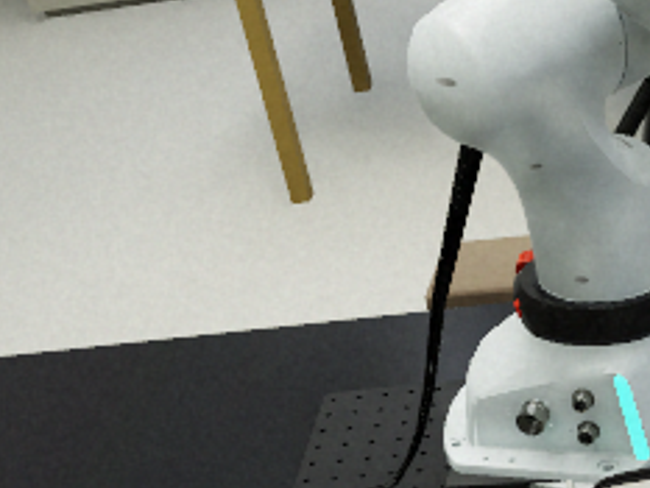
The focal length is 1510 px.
- Am I right that the surface at [397, 439] is closer to the camera than the surface at [495, 1], or not? Write 1 for yes and 0 for no.
= 0
- Am I right that the surface at [595, 397] is closer to the camera than the surface at [350, 405], or not? Write 1 for yes and 0 for no.
= 1
- Am I right that the surface at [578, 48] is closer to the camera than the surface at [352, 363], or not? Write 1 for yes and 0 for no.
= 1
- Estimate how far the surface at [397, 439] lies from the surface at [210, 366] in the physical scene. In metres, please.
= 0.29
- Along the viewing direction, how far away is the surface at [210, 366]? In metres, please.
= 1.55
